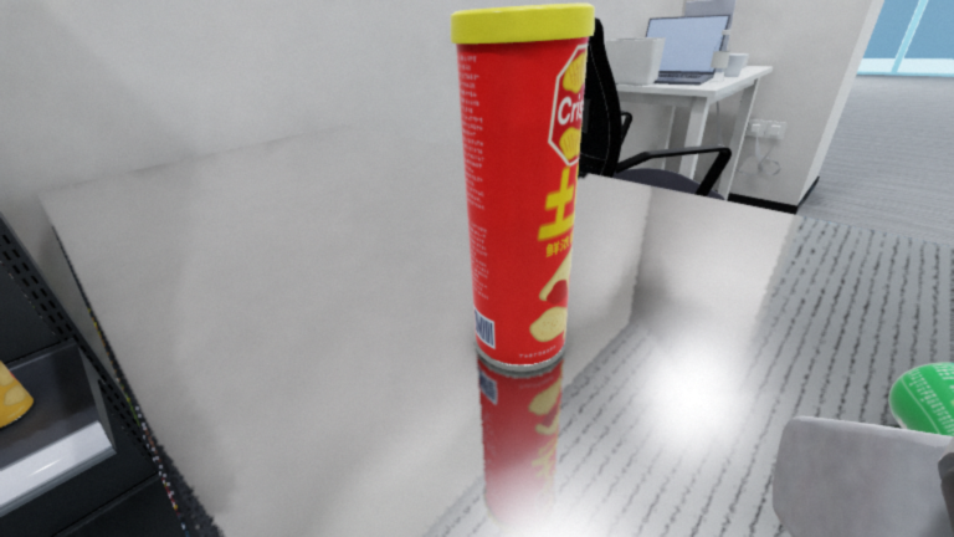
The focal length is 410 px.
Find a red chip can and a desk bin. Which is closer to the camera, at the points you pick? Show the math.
Red chip can: pixel (537, 174), depth ≈ 21.5 cm
Desk bin: pixel (632, 68), depth ≈ 174.9 cm
Compare the depths: 21.5 < 174.9
Closer: red chip can
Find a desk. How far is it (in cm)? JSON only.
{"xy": [709, 95], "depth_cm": 157.9}
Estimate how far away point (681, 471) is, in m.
0.218
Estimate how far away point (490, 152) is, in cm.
21.4
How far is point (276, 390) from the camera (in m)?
0.282
